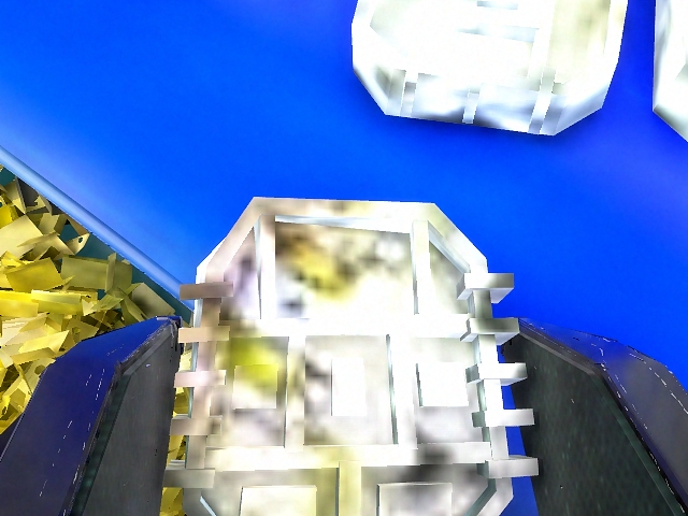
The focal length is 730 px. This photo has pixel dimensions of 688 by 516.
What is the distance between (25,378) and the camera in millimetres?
154

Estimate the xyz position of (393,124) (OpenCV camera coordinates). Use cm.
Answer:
(1.0, -2.6, 14.1)

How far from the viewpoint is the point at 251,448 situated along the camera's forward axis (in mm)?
91

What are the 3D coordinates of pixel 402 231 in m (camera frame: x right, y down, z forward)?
(0.008, -0.004, 0.102)

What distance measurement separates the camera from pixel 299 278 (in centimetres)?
9.9

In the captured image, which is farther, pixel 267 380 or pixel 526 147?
pixel 526 147

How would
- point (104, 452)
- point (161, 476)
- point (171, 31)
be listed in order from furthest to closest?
point (171, 31) > point (161, 476) > point (104, 452)

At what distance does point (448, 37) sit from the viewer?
0.129 meters

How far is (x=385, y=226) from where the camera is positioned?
0.328 ft

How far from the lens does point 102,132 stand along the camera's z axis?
0.494 ft

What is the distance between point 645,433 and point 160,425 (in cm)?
5.4

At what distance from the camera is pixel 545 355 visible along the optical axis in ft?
0.290

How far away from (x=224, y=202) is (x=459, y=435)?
0.228 ft

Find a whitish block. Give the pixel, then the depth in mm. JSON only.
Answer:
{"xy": [401, 373], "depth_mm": 93}

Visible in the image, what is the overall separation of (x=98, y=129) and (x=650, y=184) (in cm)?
10.8

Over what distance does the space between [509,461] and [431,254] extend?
0.098 feet

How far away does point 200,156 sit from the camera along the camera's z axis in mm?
146

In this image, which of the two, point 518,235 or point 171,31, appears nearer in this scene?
point 518,235
